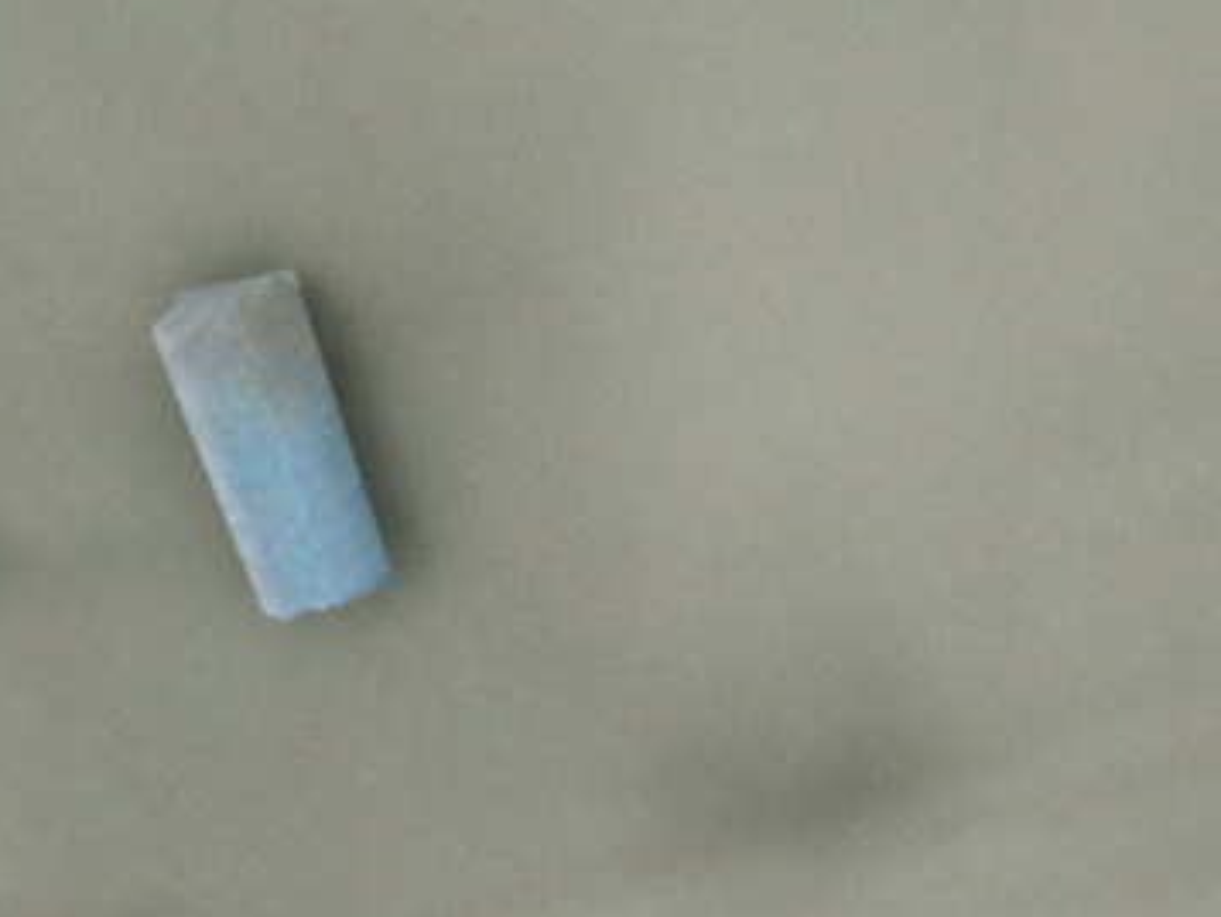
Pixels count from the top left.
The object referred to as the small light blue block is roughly 4.6 centimetres long.
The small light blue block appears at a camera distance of 11.5 centimetres.
